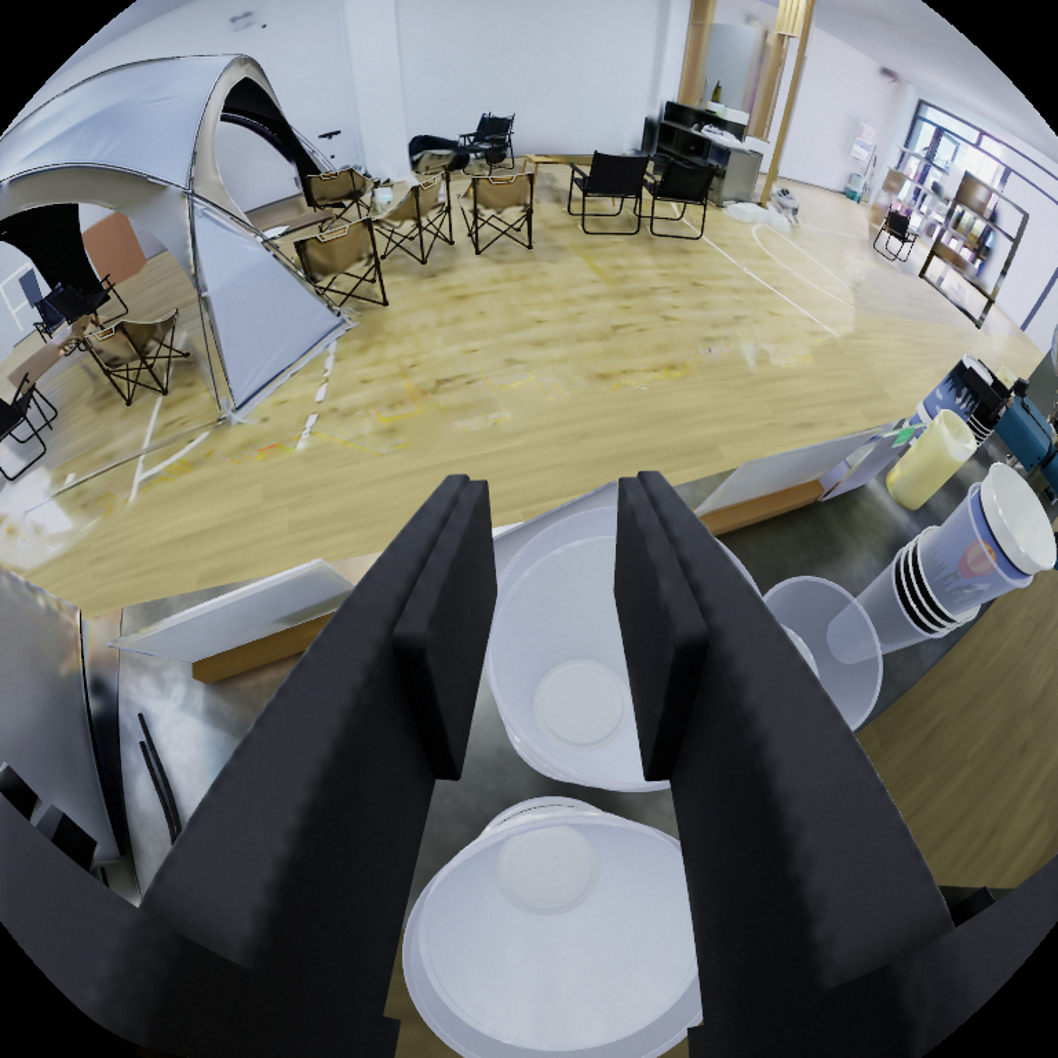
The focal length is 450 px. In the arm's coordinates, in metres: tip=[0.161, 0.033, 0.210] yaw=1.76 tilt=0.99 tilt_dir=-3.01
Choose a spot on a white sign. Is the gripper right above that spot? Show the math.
White sign: at (215, 638)
Where the gripper would land: (531, 705)
Error right in the picture ≈ -0.281 m
Error up in the picture ≈ 0.039 m
Picture right, in the arm's axes = (cos(yaw), sin(yaw)) = (cos(1.76), sin(1.76)) = (-0.188, 0.982)
Picture up, in the arm's axes = (-sin(yaw), cos(yaw)) = (-0.982, -0.188)
Move = error right × picture right + error up × picture up = -0.281 × (-0.188, 0.982) + 0.039 × (-0.982, -0.188) = (0.015, -0.283) m
Target = tip + move = (0.161, 0.033) + (0.015, -0.283) = (0.176, -0.250) m
Length of the move = √(0.015² + (-0.283)²) = 0.283 m
Lined up (within 0.02 m)? 0.283 ≥ 0.02, so no
